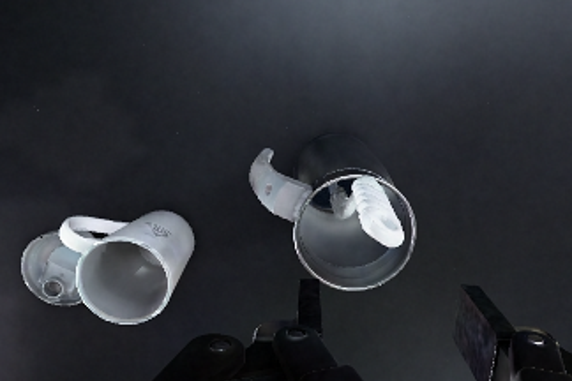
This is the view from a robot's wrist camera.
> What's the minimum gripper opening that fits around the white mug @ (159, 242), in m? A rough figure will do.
0.10
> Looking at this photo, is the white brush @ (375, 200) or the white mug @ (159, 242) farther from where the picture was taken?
white mug
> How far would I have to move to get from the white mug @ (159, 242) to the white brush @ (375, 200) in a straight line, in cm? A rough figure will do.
28
